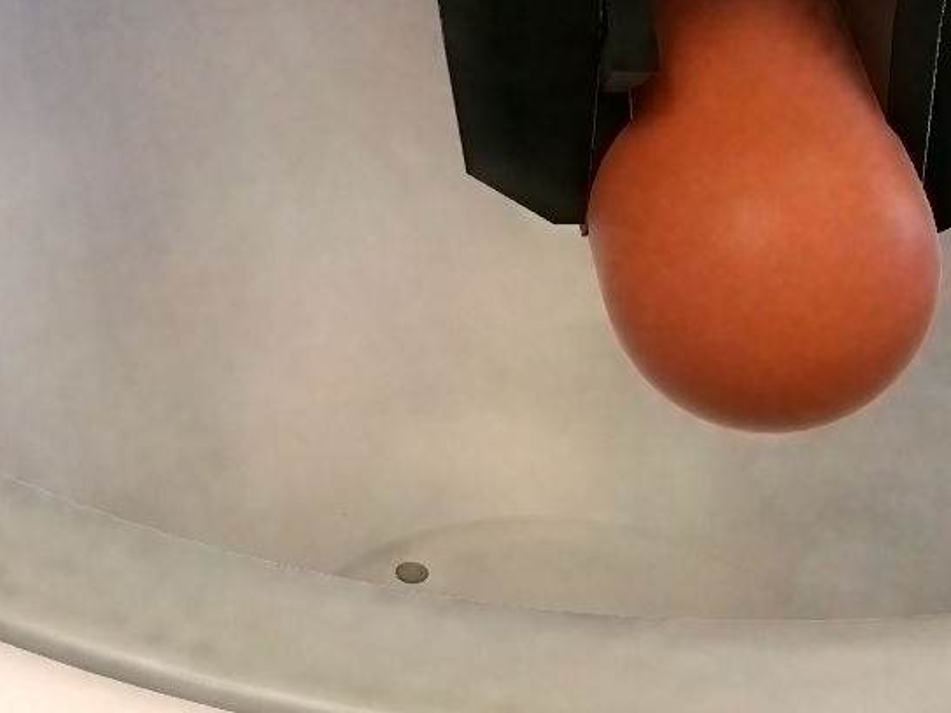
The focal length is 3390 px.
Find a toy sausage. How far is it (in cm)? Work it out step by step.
Position in the image: (710, 253)
Opposite edges: (590, 197), (870, 82)
Span in the image = √((870 − 590)² + (197 − 82)²) = 303 px
Physical span ≈ 2.0 cm
Depth = focal length × physical span / span in the image = 3390 × 2.0 / 303 = 22.4 cm
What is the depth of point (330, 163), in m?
0.308
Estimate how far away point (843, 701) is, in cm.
17.7
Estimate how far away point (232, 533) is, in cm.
28.8
